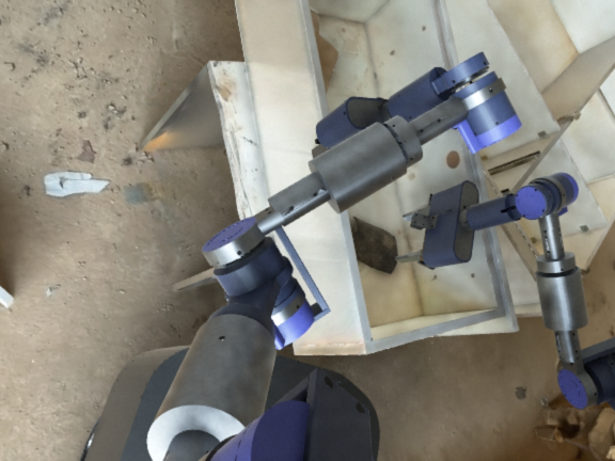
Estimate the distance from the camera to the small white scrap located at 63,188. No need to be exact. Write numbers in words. Fifty-four inches
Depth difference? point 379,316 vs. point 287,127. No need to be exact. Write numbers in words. Six inches
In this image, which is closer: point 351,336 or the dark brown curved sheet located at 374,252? Point 351,336
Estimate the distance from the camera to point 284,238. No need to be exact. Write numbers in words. Twenty-three inches
